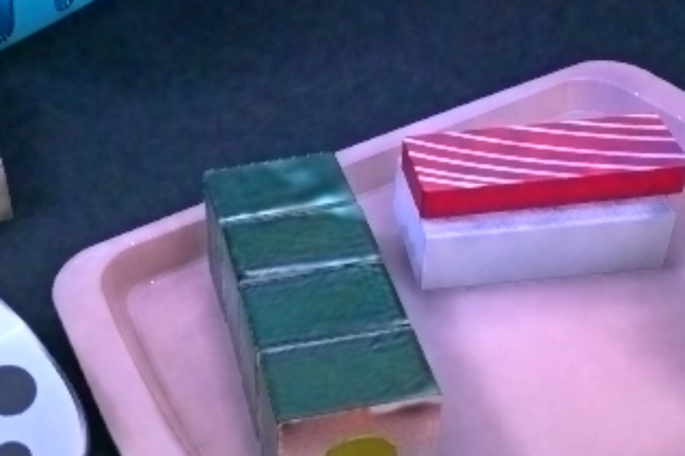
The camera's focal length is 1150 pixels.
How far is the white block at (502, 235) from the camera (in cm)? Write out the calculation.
Actual span: about 7.6 cm
Edge pixels: (397, 220), (663, 259)
Span in the image = sqrt((663 - 397)^2 + (259 - 220)^2) = 269 px
Distance = focal length * actual span / span in the image = 1150 * 7.6 / 269 = 32.5 cm
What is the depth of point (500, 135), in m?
0.324
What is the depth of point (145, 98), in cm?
40.3
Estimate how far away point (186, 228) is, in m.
0.332
